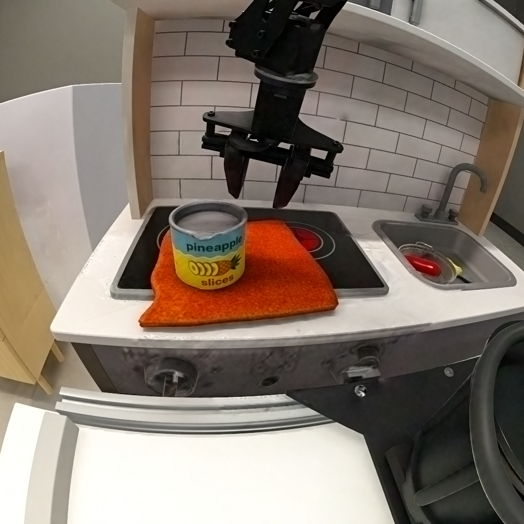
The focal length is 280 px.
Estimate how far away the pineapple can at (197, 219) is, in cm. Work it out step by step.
Physical span ≈ 6.3 cm
Endpoints: (168, 219), (247, 219)
Apparent span = 247 - 168 = 79 px
Distance from the camera = focal length × physical span / apparent span = 280 × 6.3 / 79 = 22.3 cm
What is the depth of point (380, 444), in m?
0.142
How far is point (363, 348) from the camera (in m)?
0.249
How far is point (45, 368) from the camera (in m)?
0.579
